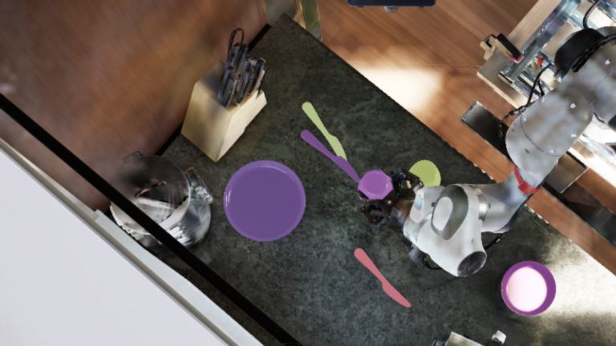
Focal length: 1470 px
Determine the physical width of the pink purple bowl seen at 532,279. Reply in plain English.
About 0.12 m across.
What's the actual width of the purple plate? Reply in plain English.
Around 0.18 m, I'd say.
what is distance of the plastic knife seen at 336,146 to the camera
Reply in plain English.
3.34 m, roughly.
